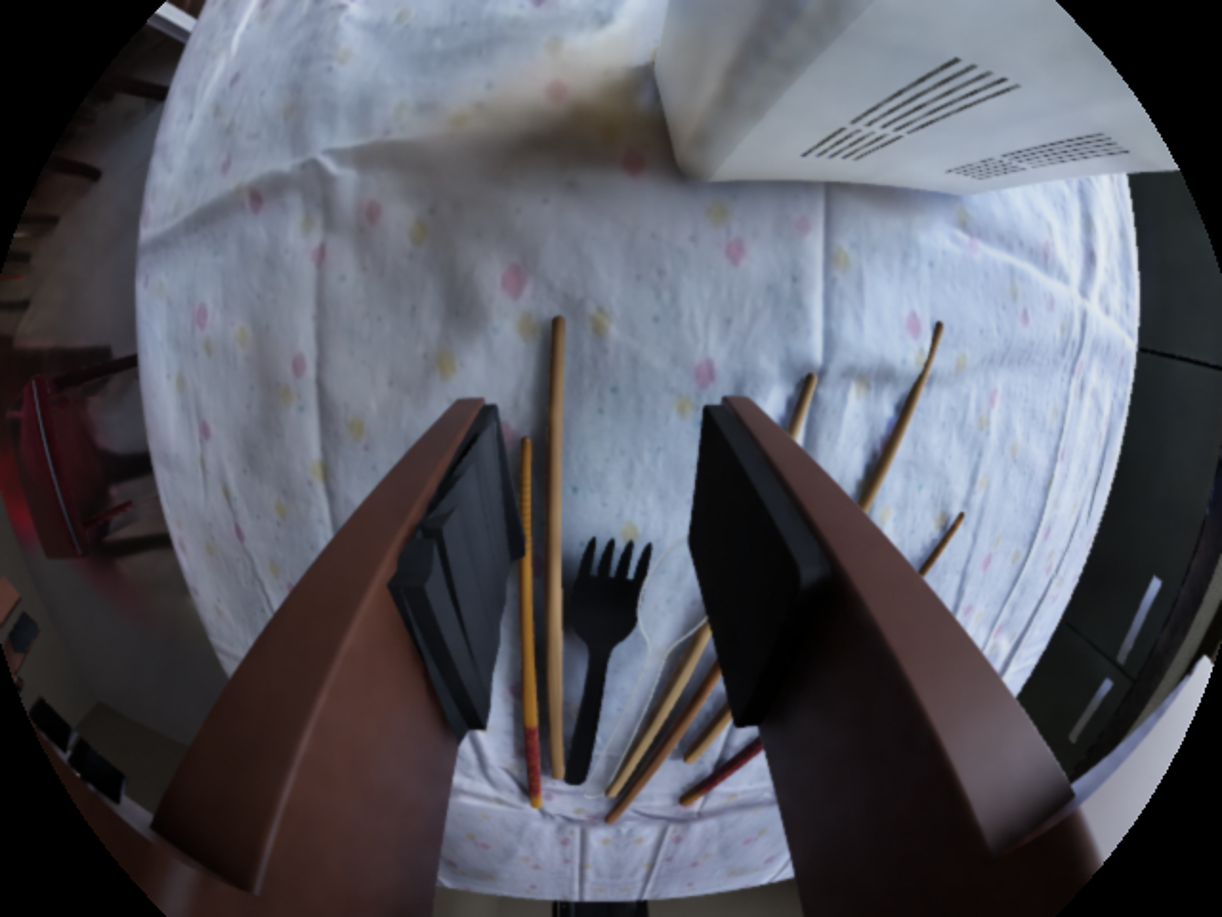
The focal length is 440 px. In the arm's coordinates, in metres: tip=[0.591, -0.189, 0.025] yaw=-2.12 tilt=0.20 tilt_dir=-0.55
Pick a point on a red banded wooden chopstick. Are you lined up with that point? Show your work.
Red banded wooden chopstick: at (524, 619)
Spot straight below the gripper: (599, 397)
Gap right in the image ≈ -0.031 m
Gap up in the image ≈ -0.086 m
Image right, in the arm's axes = (cos(yaw), sin(yaw)) = (cos(-2.12), sin(-2.12)) = (-0.522, -0.853)
Image up, in the arm's axes = (-sin(yaw), cos(yaw)) = (0.853, -0.522)
Move = gap right × image right + gap up × image up = -0.031 × (-0.522, -0.853) + (-0.086) × (0.853, -0.522) = (-0.057, 0.071) m
Goal = tip + move = (0.591, -0.189) + (-0.057, 0.071) = (0.534, -0.118) m
Distance to move = √((-0.057)² + 0.071²) = 0.091 m
Lined up (within 0.02 m)? 0.091 ≥ 0.02, so no
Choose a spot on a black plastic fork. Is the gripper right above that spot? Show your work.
Black plastic fork: at (600, 595)
Spot straight below the gripper: (599, 397)
Gap right in the image ≈ -0.001 m
Gap up in the image ≈ -0.075 m
Image right, in the arm's axes = (cos(yaw), sin(yaw)) = (cos(-2.12), sin(-2.12)) = (-0.522, -0.853)
Image up, in the arm's axes = (-sin(yaw), cos(yaw)) = (0.853, -0.522)
Move = gap right × image right + gap up × image up = -0.001 × (-0.522, -0.853) + (-0.075) × (0.853, -0.522) = (-0.063, 0.040) m
Goal = tip + move = (0.591, -0.189) + (-0.063, 0.040) = (0.528, -0.149) m
Distance to move = √((-0.063)² + 0.040²) = 0.075 m
Lined up (within 0.02 m)? 0.075 ≥ 0.02, so no
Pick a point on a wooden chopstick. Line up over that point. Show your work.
Wooden chopstick: at (554, 497)
Spot straight below the gripper: (599, 397)
Gap right in the image ≈ -0.016 m
Gap up in the image ≈ -0.033 m
Image right, in the arm's axes = (cos(yaw), sin(yaw)) = (cos(-2.12), sin(-2.12)) = (-0.522, -0.853)
Image up, in the arm's axes = (-sin(yaw), cos(yaw)) = (0.853, -0.522)
Move = gap right × image right + gap up × image up = -0.016 × (-0.522, -0.853) + (-0.033) × (0.853, -0.522) = (-0.020, 0.031) m
Goal = tip + move = (0.591, -0.189) + (-0.020, 0.031) = (0.571, -0.158) m
Distance to move = √((-0.020)² + 0.031²) = 0.037 m
Lined up before moving (within 0.02 m)? 0.037 ≥ 0.02, so no
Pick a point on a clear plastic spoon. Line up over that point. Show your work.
Clear plastic spoon: at (673, 619)
Spot straight below the gripper: (599, 397)
Gap right in the image ≈ 0.029 m
Gap up in the image ≈ -0.089 m
Image right, in the arm's axes = (cos(yaw), sin(yaw)) = (cos(-2.12), sin(-2.12)) = (-0.522, -0.853)
Image up, in the arm's axes = (-sin(yaw), cos(yaw)) = (0.853, -0.522)
Move = gap right × image right + gap up × image up = 0.029 × (-0.522, -0.853) + (-0.089) × (0.853, -0.522) = (-0.091, 0.022) m
Goal = tip + move = (0.591, -0.189) + (-0.091, 0.022) = (0.500, -0.167) m
Distance to move = √((-0.091)² + 0.022²) = 0.094 m
Lined up before moving (within 0.02 m)? 0.094 ≥ 0.02, so no
